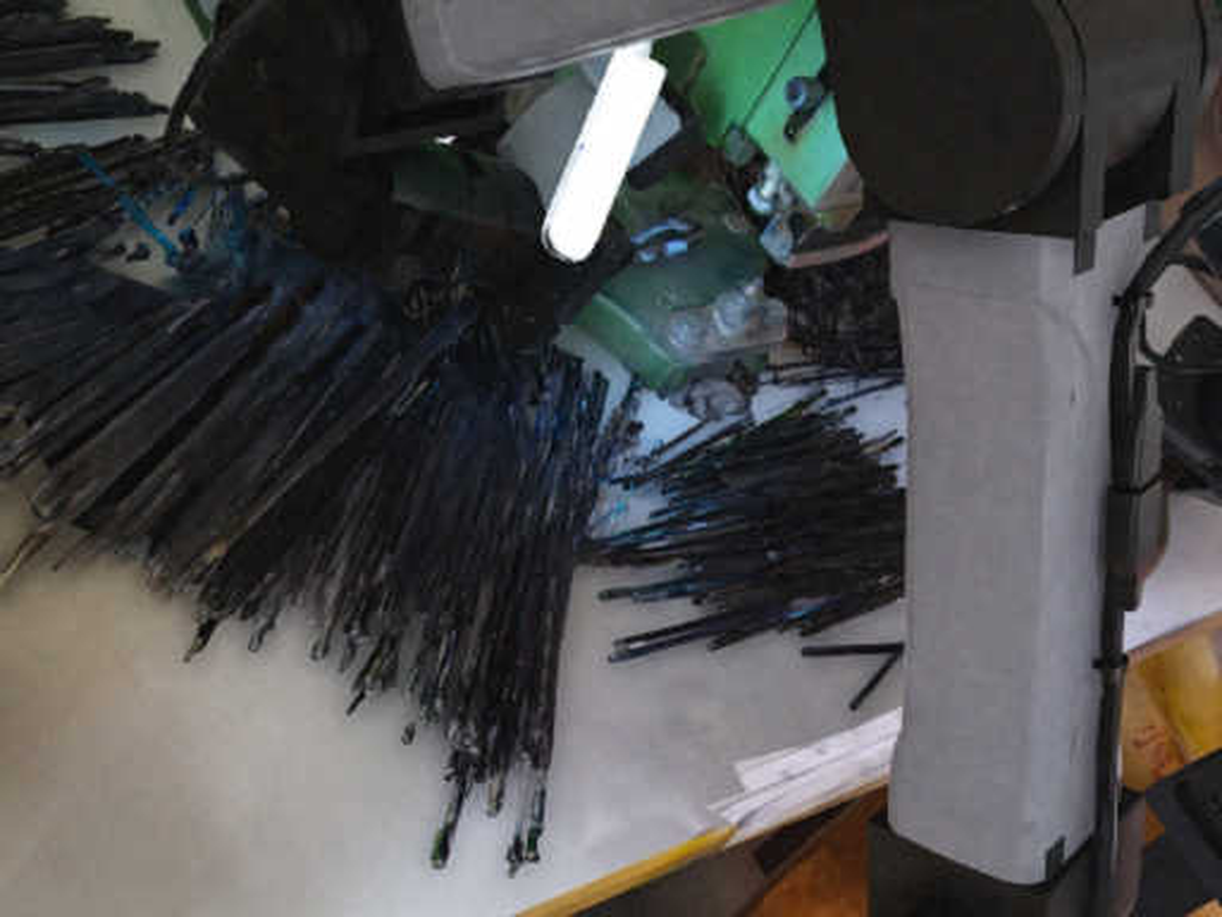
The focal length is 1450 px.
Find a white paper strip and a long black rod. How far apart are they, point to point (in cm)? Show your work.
White paper strip: at (826, 777), depth ≈ 62.3 cm
Long black rod: at (383, 392), depth ≈ 62.1 cm
Difference across the image ≈ 25.3 cm
Depth difference = 62.3 - 62.1 = 0.2 cm
Straight-line distance = sqrt(difference across the image^2 + depth difference^2) = sqrt(25.3^2 + 0.2^2) = 25.3 cm
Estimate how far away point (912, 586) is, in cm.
42.8
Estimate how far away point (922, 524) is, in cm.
41.8
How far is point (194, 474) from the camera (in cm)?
57.2
